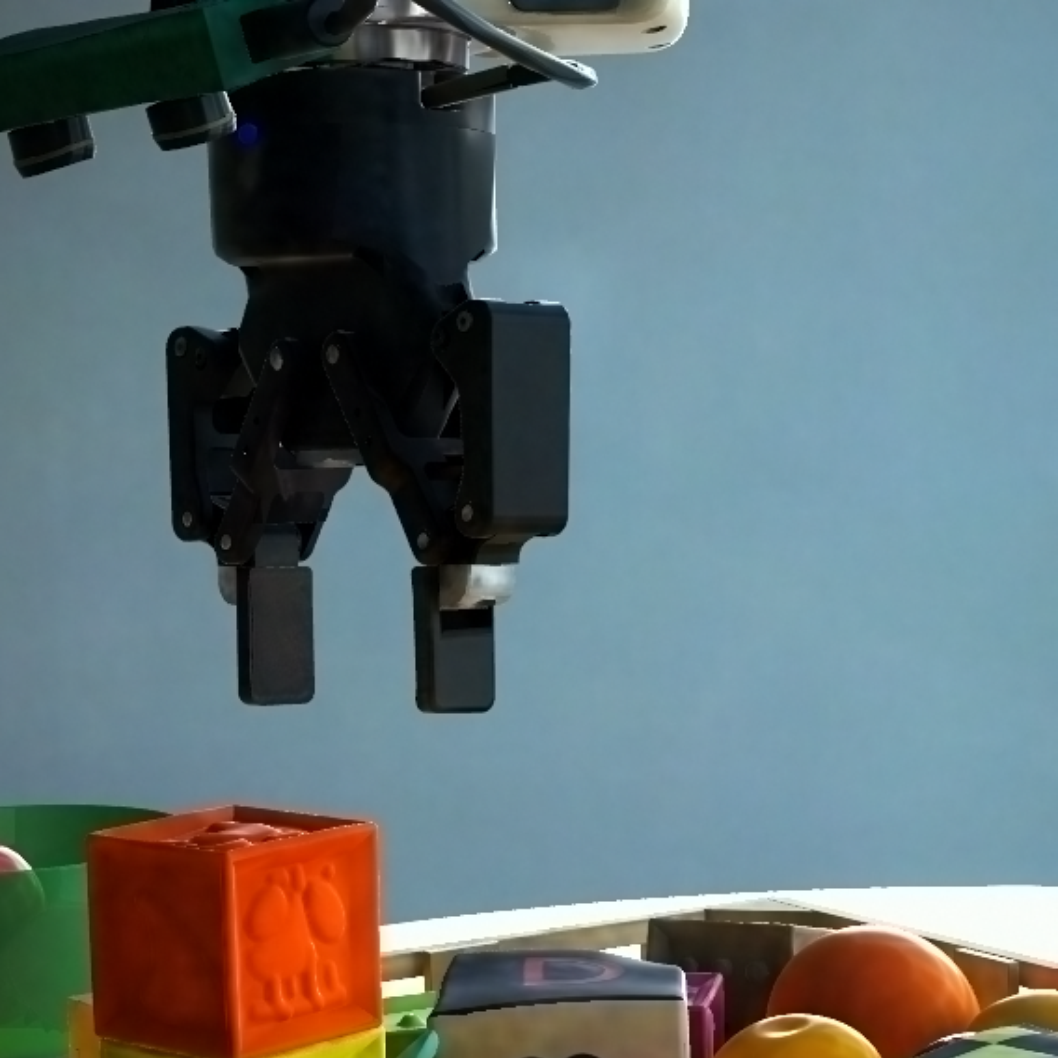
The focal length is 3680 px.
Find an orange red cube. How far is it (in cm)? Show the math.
Location: (185, 904)
Edge pixels: (89, 939), (379, 930)
Size in the image = √((379 − 89)² + (939 − 930)²) = 290 px
True size ≈ 7.5 cm
Distance = focal length × true size / size in the image = 3680 × 7.5 / 290 = 95.2 cm
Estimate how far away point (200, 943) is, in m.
0.924
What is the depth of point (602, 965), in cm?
113.7
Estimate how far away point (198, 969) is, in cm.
92.5
